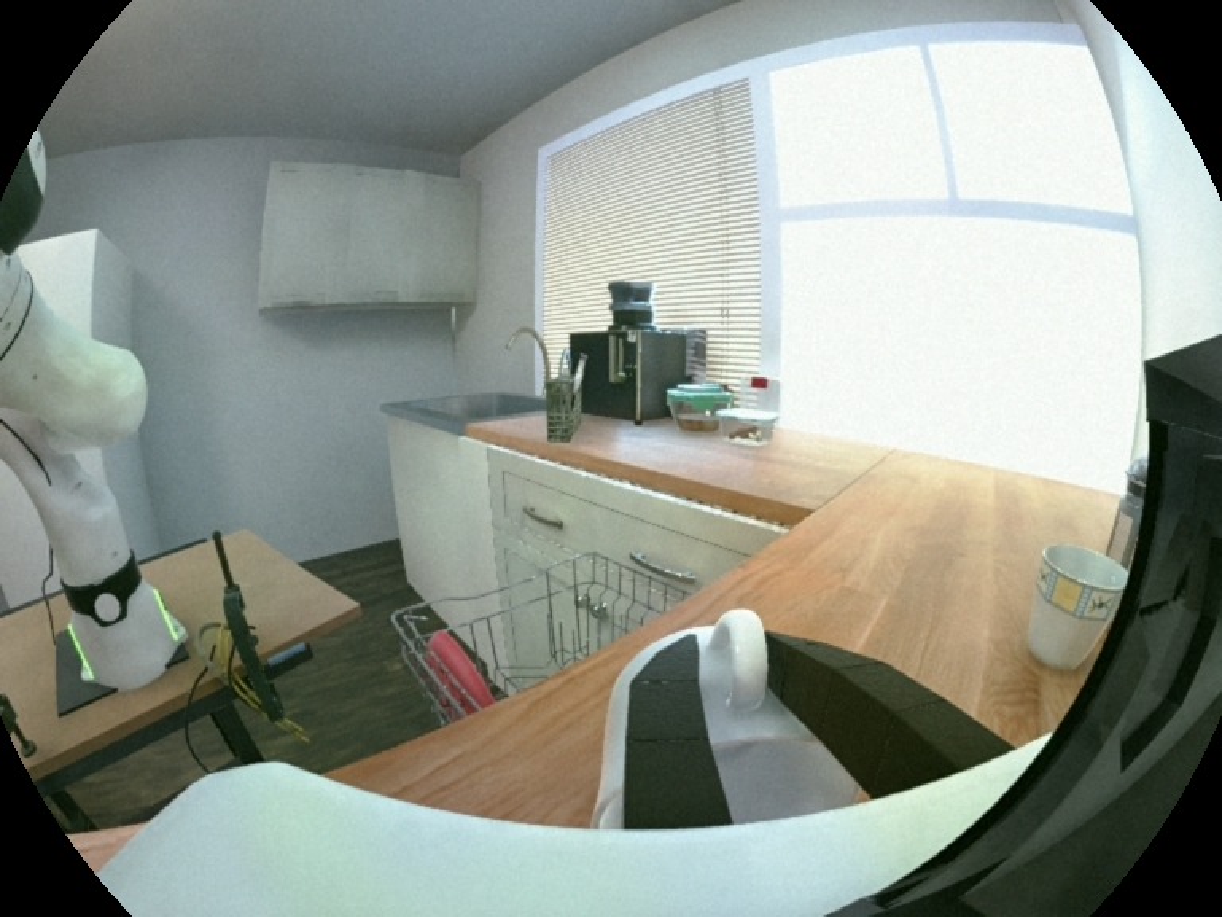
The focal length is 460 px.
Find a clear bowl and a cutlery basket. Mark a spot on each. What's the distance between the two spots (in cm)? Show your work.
Clear bowl: pixel (700, 417), depth ≈ 108.0 cm
Cutlery basket: pixel (551, 386), depth ≈ 103.3 cm
Gap across the image ≈ 35.9 cm
Depth gap = 108.0 − 103.3 = 4.7 cm
Distance = √(gap across the image² + depth gap²) = √(35.9² + 4.7²) = 36.2 cm
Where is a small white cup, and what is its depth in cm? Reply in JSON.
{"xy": [1058, 621], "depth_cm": 19.9}
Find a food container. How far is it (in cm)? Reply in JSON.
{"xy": [747, 430], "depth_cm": 98.1}
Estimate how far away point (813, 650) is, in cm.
11.8
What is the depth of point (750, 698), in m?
0.121
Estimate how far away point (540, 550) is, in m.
1.036
